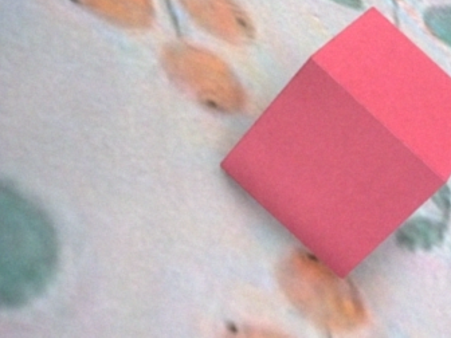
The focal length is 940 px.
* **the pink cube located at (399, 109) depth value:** 182mm
